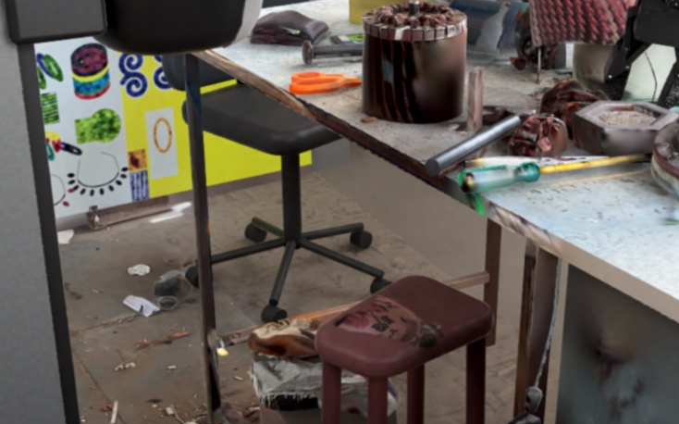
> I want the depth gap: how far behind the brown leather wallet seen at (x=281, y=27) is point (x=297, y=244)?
~0.99 m
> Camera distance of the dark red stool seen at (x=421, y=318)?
~1.49 m
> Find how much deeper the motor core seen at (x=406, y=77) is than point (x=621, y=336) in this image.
~0.30 m
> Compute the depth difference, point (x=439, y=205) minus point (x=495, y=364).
~0.80 m
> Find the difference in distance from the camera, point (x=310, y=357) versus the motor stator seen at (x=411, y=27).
~0.60 m
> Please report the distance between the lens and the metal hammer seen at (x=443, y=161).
~1.19 m
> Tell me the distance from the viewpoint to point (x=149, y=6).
~0.97 m
